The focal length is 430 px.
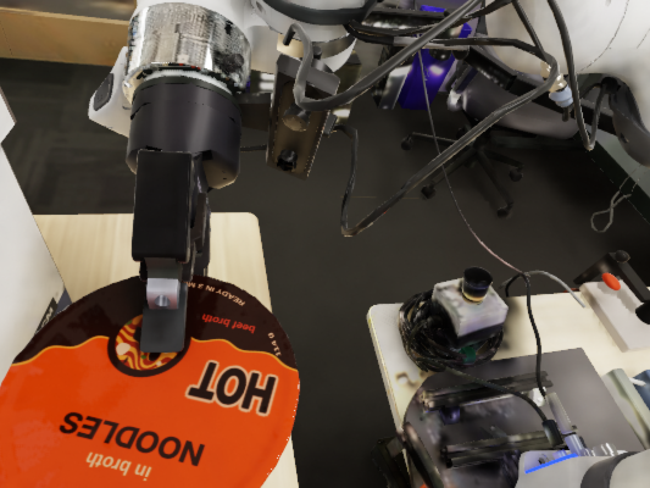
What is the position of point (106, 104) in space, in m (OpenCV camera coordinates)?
(-0.162, -0.103, 0.314)

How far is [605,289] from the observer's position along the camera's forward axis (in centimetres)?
76.0

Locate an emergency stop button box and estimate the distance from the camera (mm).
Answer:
(451, 308), 582 mm

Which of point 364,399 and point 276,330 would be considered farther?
point 364,399

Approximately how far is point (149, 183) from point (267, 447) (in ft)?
0.47

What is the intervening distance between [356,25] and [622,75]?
292 mm

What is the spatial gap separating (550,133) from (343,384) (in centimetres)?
125.1

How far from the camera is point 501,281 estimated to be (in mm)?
1805

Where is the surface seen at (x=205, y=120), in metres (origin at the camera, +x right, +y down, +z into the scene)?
(-0.076, -0.079, 0.271)

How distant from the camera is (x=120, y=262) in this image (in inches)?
22.58

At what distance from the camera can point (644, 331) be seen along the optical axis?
0.71m

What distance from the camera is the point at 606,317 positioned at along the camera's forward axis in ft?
2.37

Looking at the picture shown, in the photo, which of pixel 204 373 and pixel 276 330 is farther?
pixel 276 330

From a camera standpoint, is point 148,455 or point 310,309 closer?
point 148,455

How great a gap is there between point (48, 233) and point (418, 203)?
167.4cm

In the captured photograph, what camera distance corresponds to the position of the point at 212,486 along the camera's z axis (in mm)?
191

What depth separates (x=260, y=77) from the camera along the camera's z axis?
1.99 m

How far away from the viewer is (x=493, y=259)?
1881 millimetres
